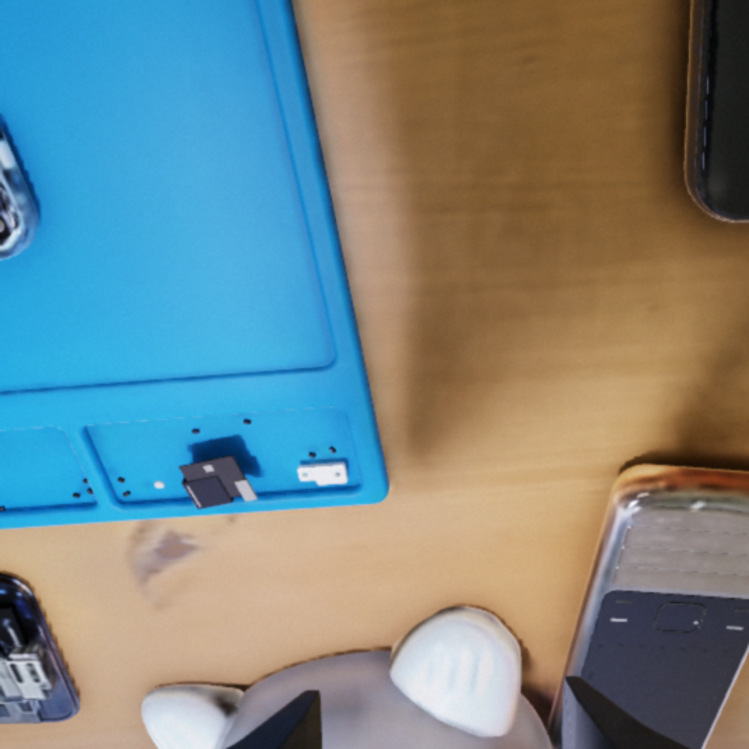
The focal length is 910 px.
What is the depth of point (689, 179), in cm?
16.2
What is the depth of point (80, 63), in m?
0.155
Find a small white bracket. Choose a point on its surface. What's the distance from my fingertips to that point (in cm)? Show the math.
Where the fingertips would meet: at (441, 714), depth ≈ 16.9 cm
Small white bracket: at (324, 478), depth ≈ 20.9 cm
Ahead = object depth − fingertip depth = 20.9 − 16.9 = 4.0 cm
Right of the fingertips ≈ -2.7 cm
Down from the fingertips ≈ -3.7 cm
Total distance = √(ahead² + right² + down²) = √(4.0² + (-2.7)² + (-3.7)²) = 6.1 cm
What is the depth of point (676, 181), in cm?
16.9
